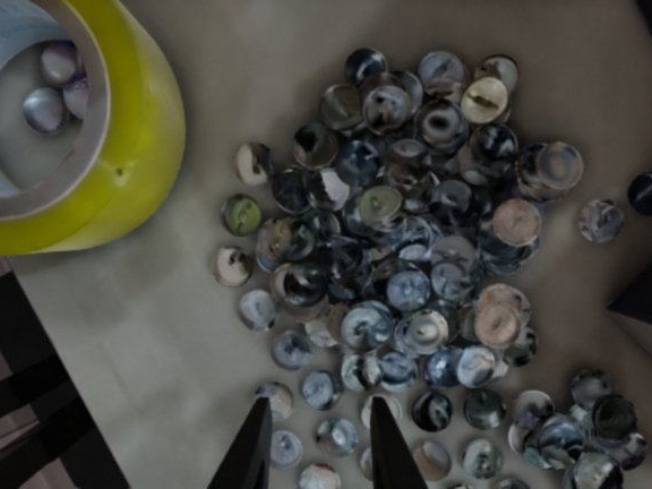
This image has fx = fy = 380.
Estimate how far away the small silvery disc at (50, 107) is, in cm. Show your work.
Actual span ~ 2.1 cm
Endpoints: (30, 127), (62, 96)
Span in the image = sqrt((62 - 30)**2 + (127 - 96)**2) = 45 px
Distance from the camera = focal length * actual span / span in the image = 380 * 2.1 / 45 = 17.7 cm
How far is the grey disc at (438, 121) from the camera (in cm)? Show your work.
Actual span ~ 2.0 cm
Endpoints: (416, 121), (464, 121)
Span in the image = 464 - 416 = 48 px
Distance from the camera = focal length * actual span / span in the image = 380 * 2.0 / 48 = 15.8 cm
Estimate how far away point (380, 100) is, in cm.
15.9
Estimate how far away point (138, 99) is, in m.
0.142
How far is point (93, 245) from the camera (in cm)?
18.0
